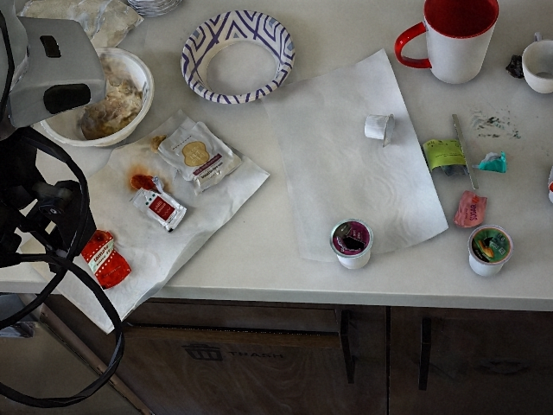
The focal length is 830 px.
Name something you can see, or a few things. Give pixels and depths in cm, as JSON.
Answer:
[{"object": "patterned dish", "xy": [235, 52], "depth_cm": 115.2}, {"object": "white bowl", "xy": [116, 58], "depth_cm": 111.3}, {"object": "lime green wrapper", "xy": [450, 164], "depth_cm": 99.8}, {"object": "small white container", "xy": [493, 255], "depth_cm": 92.2}]

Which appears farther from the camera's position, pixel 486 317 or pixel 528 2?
pixel 528 2

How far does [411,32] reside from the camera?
102.2 cm

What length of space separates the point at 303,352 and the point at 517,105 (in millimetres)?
466

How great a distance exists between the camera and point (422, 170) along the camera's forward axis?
3.324ft

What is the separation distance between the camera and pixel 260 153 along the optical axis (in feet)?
3.519

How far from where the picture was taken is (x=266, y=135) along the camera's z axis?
1084 mm

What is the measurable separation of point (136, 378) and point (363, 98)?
0.669 m

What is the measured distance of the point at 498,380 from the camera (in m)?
1.271

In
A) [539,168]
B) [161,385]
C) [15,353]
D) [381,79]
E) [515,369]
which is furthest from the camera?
[161,385]

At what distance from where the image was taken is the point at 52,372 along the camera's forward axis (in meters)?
1.397

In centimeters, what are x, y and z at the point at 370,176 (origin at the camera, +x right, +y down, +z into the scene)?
(11.7, -3.8, 103.6)

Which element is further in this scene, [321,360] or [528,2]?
[321,360]

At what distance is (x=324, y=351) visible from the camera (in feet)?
3.990

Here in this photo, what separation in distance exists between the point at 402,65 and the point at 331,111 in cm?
11.7

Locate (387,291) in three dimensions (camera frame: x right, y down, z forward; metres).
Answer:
(0.129, 0.098, 0.965)

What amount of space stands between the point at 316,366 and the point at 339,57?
1.558 ft

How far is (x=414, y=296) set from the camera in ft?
3.163
